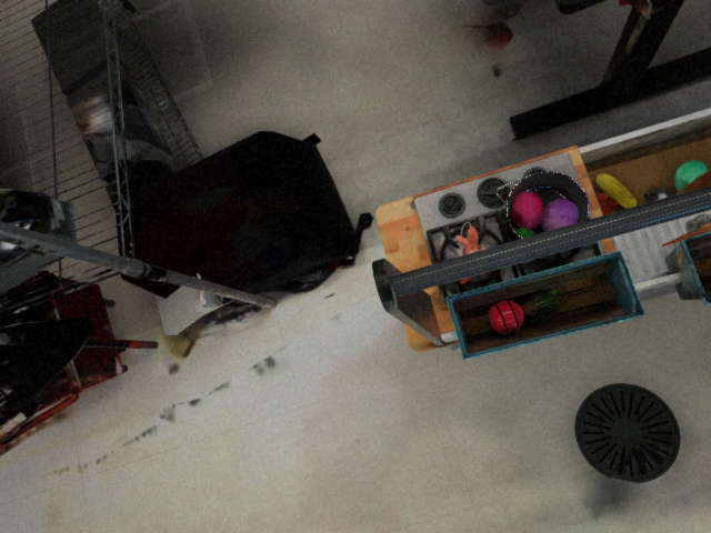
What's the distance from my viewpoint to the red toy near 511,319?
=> 0.77 m.
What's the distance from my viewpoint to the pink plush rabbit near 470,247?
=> 0.91 m.
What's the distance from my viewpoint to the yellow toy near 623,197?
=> 0.98 m.
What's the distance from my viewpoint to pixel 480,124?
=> 1.60 m.
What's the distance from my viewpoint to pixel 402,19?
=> 1.73 m.
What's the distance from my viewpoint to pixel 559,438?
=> 1.40 m.
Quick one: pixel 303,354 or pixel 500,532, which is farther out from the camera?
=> Pixel 303,354.
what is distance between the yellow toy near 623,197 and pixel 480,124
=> 0.70 m.
